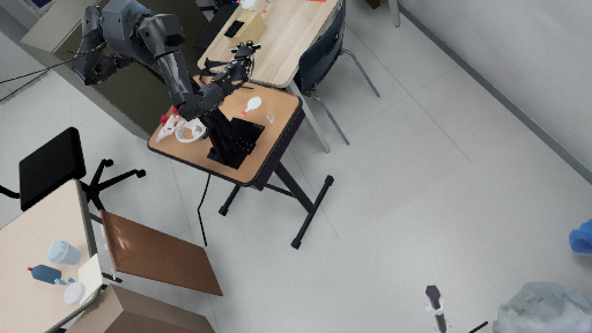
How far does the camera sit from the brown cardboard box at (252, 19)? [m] 2.00 meters.
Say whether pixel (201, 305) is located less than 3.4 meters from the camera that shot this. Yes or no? Yes.
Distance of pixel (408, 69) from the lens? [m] 2.56 meters.
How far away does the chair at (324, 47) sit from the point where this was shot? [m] 1.93 meters.
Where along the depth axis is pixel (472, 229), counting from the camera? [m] 1.95 meters.
